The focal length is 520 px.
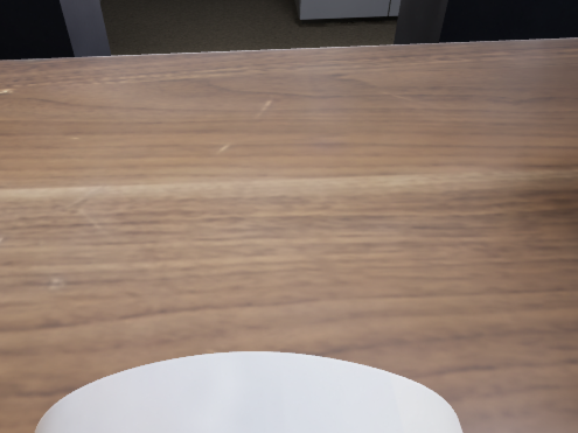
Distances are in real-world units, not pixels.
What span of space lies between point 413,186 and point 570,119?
0.084m

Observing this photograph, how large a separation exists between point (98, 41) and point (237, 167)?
47.1 centimetres

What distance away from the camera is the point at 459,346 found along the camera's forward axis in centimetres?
14.1

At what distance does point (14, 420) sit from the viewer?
0.121m

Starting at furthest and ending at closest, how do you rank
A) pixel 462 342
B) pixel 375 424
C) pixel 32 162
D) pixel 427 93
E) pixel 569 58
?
pixel 569 58 → pixel 427 93 → pixel 32 162 → pixel 462 342 → pixel 375 424

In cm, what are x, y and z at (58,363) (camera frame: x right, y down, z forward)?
(-6.1, 3.9, 13.3)

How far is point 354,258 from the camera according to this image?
0.534 feet

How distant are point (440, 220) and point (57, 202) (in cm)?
13.3

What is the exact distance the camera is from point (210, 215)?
6.90 inches

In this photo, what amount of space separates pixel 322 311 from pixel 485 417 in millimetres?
47

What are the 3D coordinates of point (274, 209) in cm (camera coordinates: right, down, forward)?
(-0.5, -0.2, 17.8)

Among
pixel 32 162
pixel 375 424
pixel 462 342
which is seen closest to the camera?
pixel 375 424

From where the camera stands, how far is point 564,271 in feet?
0.530

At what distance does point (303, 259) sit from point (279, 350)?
3.3 cm

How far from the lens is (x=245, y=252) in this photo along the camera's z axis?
6.43 inches

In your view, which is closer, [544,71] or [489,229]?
[489,229]

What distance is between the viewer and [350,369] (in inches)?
2.53

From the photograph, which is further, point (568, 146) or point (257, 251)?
point (568, 146)

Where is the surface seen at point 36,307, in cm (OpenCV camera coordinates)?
(-7.3, 2.6, 14.5)

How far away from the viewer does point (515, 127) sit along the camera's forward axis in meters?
0.218

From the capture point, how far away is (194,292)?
0.151 metres

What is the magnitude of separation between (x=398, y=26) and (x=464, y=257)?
1.788ft
